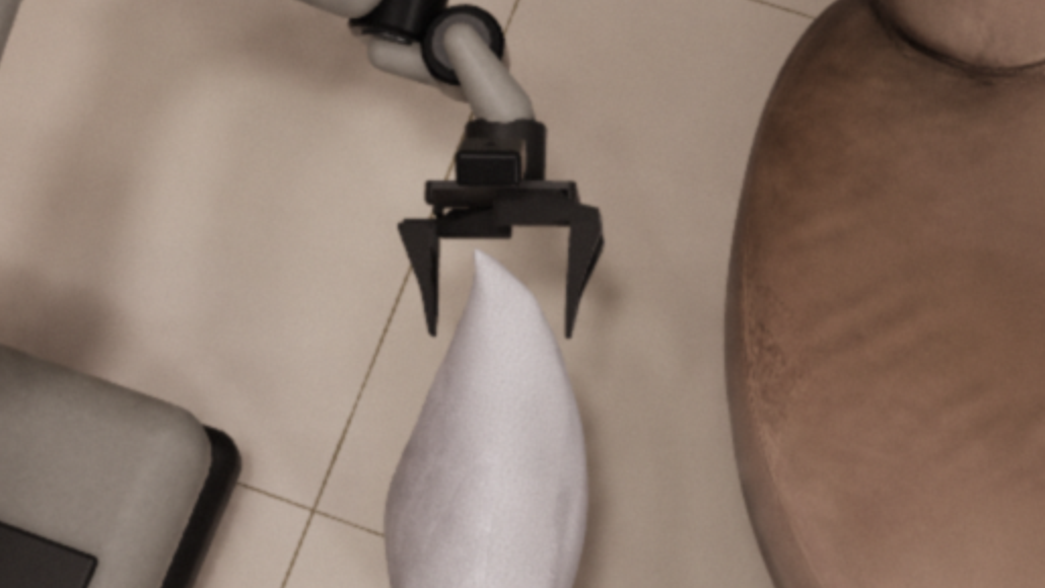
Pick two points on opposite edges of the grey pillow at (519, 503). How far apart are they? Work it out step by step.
Physical size ~ 14.0 cm
Edges: (399, 460), (585, 527)
Size in the image = sqrt((585 - 399)**2 + (527 - 460)**2) = 198 px
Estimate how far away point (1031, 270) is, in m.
1.19
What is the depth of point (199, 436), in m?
1.42
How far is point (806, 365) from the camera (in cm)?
118.3
